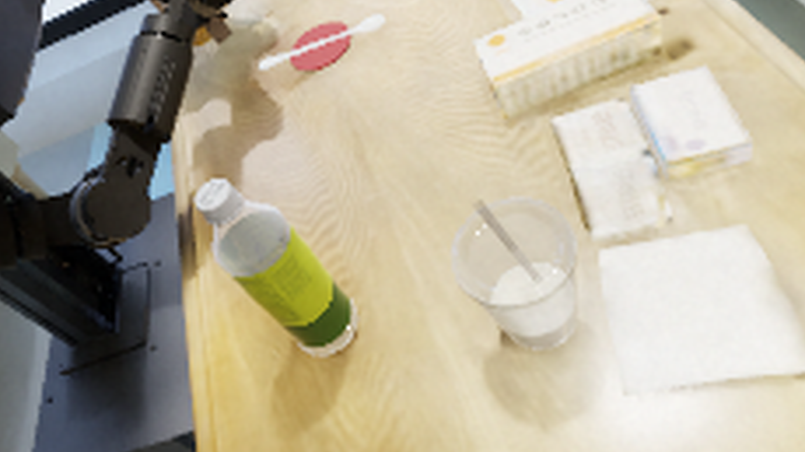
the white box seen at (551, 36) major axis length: 16 cm
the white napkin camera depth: 53 cm
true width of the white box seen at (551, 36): 9 cm
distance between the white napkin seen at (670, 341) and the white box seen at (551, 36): 31 cm
